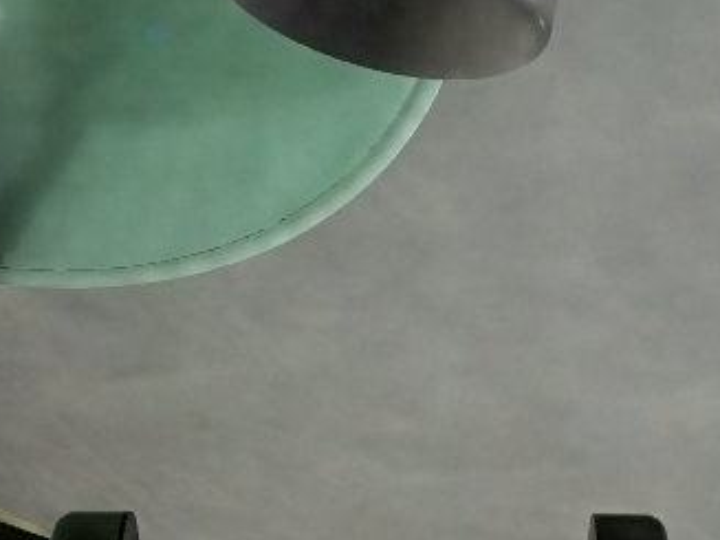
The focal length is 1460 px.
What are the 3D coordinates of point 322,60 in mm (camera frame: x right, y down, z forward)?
(-5, -31, 213)

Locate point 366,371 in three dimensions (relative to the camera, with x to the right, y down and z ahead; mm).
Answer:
(2, 25, 360)

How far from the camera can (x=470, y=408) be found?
0.364 meters

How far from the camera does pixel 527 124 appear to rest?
0.284 metres

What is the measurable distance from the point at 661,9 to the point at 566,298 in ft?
0.282

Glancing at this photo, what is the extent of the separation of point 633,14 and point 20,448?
23.8cm

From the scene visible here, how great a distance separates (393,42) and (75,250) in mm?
164

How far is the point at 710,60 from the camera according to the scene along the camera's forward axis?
26.2 centimetres

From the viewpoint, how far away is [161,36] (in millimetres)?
236

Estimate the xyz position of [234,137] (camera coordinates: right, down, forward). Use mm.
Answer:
(-19, -20, 221)

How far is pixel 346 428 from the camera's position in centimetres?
38.1

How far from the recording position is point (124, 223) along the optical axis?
22.3 cm

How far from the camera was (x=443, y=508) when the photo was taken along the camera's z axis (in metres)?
0.403

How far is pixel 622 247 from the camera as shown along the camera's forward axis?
12.07 inches

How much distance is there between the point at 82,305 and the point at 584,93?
0.478ft

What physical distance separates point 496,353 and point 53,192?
0.142m

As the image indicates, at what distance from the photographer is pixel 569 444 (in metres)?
0.367
